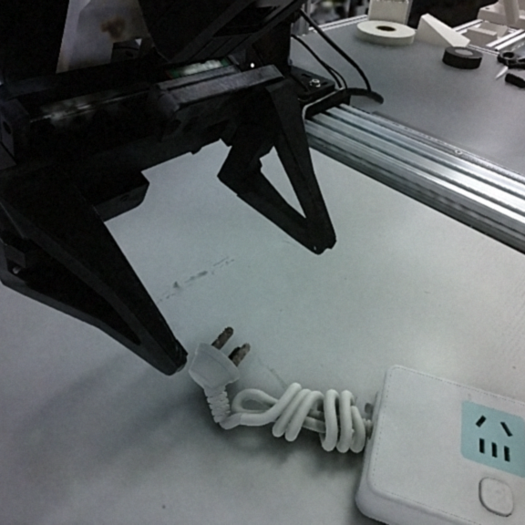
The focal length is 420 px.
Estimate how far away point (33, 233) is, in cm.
12.4
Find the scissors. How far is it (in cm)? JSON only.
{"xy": [515, 63], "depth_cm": 74.7}
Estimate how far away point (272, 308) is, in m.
0.323
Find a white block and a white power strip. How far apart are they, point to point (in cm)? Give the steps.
White block: pixel (433, 30), depth ≈ 82.2 cm
White power strip: pixel (430, 459), depth ≈ 21.5 cm
Difference in the image plane ≈ 59.0 cm
Depth difference = 82.2 - 21.5 = 60.7 cm
Straight-line distance = √(difference in the image plane² + depth difference²) = √(59.0² + 60.7²) = 84.6 cm
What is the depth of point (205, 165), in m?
0.468
